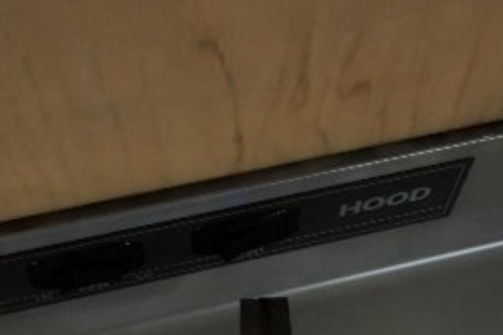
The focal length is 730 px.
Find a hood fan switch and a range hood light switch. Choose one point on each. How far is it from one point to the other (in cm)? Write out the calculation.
Hood fan switch: pixel (73, 281), depth ≈ 20.0 cm
Range hood light switch: pixel (236, 245), depth ≈ 20.3 cm
Gap in the image plane ≈ 4.6 cm
Depth gap = 20.3 - 20.0 = 0.3 cm
Distance = sqrt(gap in the image plane^2 + depth gap^2) = sqrt(4.6^2 + 0.3^2) = 4.6 cm
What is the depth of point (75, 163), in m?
0.17
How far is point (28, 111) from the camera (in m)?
0.15
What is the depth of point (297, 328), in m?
0.24
